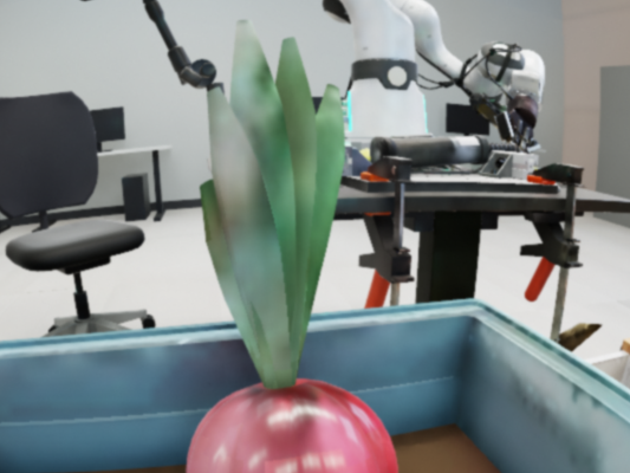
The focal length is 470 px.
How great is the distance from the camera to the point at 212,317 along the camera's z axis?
2069mm

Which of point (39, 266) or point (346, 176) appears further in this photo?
point (39, 266)

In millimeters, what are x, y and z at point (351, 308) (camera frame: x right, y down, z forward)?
(171, 330, 2184)

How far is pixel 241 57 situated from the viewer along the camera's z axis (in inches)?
3.49

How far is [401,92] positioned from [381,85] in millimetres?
37

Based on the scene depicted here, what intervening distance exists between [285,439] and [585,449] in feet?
0.209

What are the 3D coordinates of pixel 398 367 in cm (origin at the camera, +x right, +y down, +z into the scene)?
(2.4, 3.6, 12.6)

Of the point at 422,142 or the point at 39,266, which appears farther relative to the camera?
the point at 39,266

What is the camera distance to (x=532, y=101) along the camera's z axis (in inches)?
38.88

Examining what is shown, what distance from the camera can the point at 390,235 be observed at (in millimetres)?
548

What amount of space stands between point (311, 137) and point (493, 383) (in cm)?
7.8

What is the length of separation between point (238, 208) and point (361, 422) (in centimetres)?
4.4

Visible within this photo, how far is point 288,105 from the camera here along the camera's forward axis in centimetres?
9.8

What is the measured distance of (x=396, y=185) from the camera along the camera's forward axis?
1.692 ft

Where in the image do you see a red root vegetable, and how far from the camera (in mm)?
(290, 439), 70 mm

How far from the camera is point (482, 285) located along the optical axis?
2.518m

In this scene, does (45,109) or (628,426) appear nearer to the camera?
(628,426)

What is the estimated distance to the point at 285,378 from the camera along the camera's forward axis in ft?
0.279
